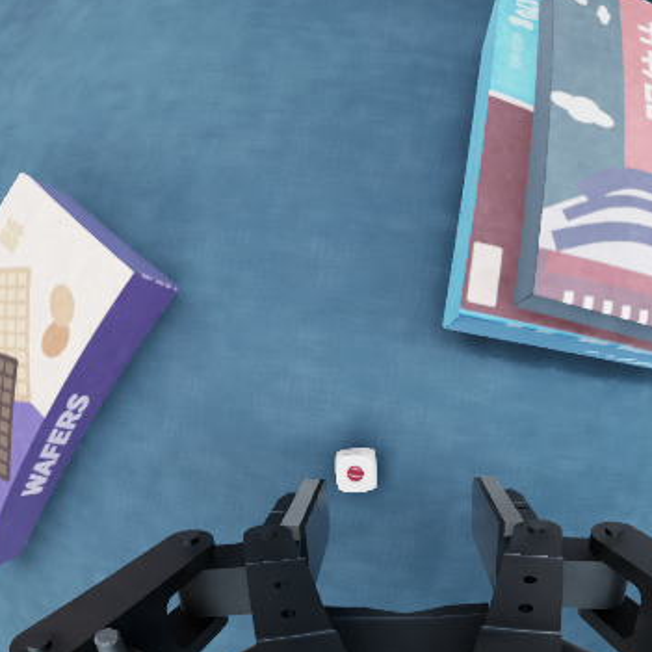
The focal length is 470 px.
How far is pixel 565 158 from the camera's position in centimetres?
13.6

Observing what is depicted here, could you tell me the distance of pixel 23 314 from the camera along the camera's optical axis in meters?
0.199

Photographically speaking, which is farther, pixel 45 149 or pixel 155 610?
pixel 45 149

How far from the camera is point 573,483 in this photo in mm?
202

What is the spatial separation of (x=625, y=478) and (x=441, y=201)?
171mm

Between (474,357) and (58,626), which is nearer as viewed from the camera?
(58,626)

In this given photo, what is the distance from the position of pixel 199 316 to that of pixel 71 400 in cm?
7.8

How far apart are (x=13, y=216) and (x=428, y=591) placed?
0.284m

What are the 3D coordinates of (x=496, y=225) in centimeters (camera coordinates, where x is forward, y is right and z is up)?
(16.0, 6.1, 3.7)

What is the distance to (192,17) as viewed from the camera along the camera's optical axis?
25.3 centimetres

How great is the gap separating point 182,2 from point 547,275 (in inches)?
11.31

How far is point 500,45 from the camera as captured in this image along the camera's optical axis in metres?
0.165

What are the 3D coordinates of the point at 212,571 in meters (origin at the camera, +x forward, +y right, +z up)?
(0.098, -0.028, -0.056)

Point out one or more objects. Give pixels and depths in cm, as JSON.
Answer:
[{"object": "white die", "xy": [352, 465], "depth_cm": 20.2}]

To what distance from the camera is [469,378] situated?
214 mm

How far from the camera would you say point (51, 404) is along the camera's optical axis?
0.636 feet

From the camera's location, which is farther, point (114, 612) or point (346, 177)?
point (346, 177)

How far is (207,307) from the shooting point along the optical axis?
23.5 centimetres
